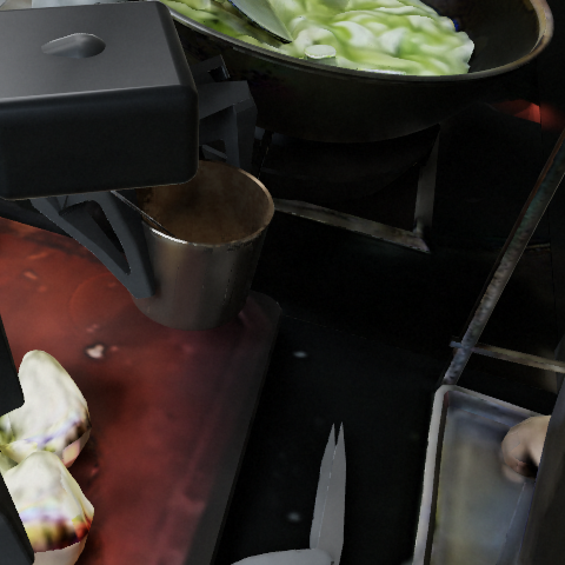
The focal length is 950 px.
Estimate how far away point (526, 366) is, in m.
0.61
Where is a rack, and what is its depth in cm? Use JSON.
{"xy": [467, 463], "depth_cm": 53.8}
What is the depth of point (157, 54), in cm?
18.9
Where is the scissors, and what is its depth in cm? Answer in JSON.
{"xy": [332, 519], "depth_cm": 48.5}
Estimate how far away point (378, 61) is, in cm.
71.7
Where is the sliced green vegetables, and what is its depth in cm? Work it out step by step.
Position in the image: (343, 35)
Opposite edges: (300, 20), (387, 52)
Size in pixels = √((387 − 300)² + (52 − 20)²) = 93 px
True size ≈ 7.4 cm
Depth = focal length × true size ÷ size in pixels = 950 × 7.4 ÷ 93 = 75.6 cm
